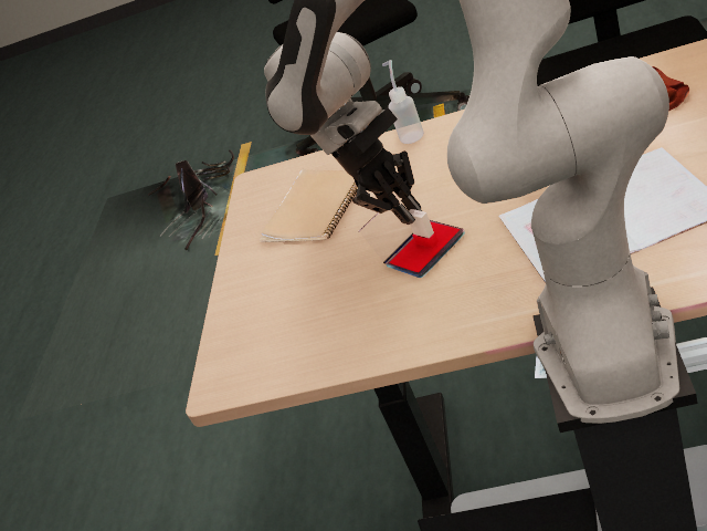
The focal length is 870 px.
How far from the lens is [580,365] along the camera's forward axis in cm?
108.0

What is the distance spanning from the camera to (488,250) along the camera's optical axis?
143.1 cm

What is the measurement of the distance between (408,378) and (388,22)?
1.911 meters

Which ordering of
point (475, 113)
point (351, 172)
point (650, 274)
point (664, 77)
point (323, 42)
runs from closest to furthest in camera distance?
point (475, 113), point (323, 42), point (650, 274), point (351, 172), point (664, 77)

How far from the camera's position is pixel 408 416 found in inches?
70.81

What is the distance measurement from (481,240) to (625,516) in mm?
486

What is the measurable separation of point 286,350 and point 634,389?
0.565 m

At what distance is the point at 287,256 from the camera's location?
1613 mm

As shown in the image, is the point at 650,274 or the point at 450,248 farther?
the point at 450,248

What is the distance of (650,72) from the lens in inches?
37.54

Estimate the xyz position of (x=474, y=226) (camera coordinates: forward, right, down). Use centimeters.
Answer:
(149.3, 20.7, -6.7)

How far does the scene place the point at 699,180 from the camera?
1.382 m

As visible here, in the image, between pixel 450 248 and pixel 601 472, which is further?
pixel 450 248

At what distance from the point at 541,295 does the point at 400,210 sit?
0.356 meters

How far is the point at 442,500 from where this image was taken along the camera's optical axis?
6.432 feet

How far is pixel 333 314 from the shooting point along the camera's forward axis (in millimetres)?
1440

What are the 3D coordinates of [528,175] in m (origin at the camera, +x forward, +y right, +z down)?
(0.962, 0.193, -0.099)
